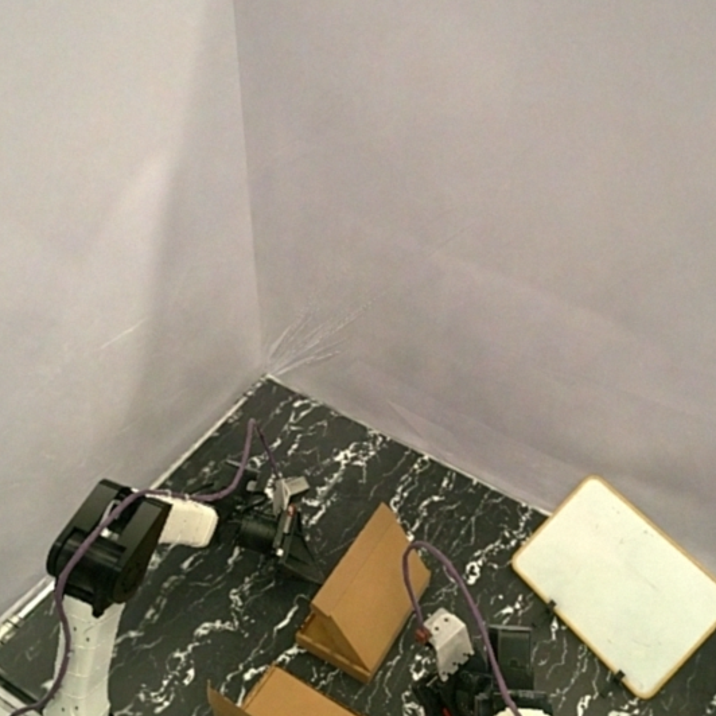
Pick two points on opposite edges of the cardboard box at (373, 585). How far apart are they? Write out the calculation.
Actual size ~ 22.3 cm
Edge pixels: (328, 661), (405, 534)
Size in the image = sqrt((405 - 328)**2 + (661 - 534)**2) = 149 px
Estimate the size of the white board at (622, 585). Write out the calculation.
Actual size ~ 30.0 cm
Edge pixels: (549, 516), (693, 652)
Size in the image = sqrt((693 - 549)**2 + (652 - 516)**2) = 198 px
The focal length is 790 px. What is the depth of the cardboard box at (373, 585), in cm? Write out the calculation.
Distance from the camera = focal length * actual size / size in the image = 790 * 22.3 / 149 = 118.2 cm
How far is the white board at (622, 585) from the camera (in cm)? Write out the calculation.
Distance from the camera = focal length * actual size / size in the image = 790 * 30.0 / 198 = 119.7 cm
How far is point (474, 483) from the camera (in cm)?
149.2
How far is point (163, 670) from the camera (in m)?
1.192
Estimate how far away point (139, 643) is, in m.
1.219
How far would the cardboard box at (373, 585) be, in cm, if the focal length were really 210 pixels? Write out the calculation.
Distance from the camera = focal length * actual size / size in the image = 210 * 22.3 / 149 = 31.4 cm
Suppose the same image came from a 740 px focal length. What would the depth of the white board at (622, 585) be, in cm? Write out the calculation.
Distance from the camera = focal length * actual size / size in the image = 740 * 30.0 / 198 = 112.1 cm
